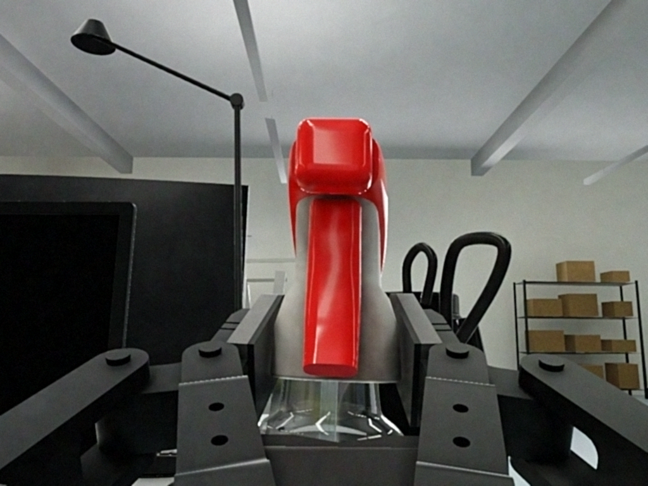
Query: For this image, determine the depth of the surface at x=216, y=250.
Result: 915 mm
Query: Depth comparison between the surface at x=72, y=304 and the surface at x=213, y=384: which is farther?
Result: the surface at x=72, y=304
Query: Find the distance between the surface at x=72, y=304 and the surface at x=194, y=322.
Result: 357 mm
